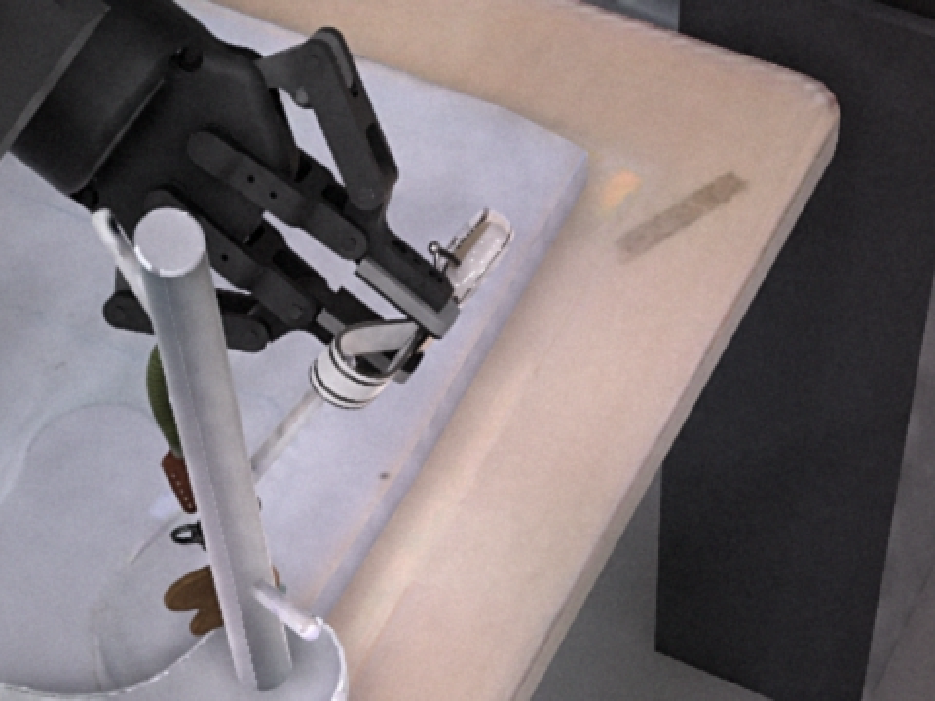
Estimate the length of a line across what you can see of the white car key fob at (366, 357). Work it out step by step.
Physical span ≈ 2.2 cm
Endpoints: (340, 331), (389, 380)
Span in the image = √((389 − 340)² + (380 − 331)²) = 69 px
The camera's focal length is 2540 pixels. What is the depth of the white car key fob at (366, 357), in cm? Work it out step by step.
Depth = focal length × physical span ÷ span in the image = 2540 × 2.2 ÷ 69 = 81.0 cm
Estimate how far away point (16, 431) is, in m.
1.018
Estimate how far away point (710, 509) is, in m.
1.500
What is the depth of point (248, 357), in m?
1.034
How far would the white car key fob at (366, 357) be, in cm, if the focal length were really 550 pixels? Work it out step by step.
Depth = focal length × physical span ÷ span in the image = 550 × 2.2 ÷ 69 = 17.5 cm
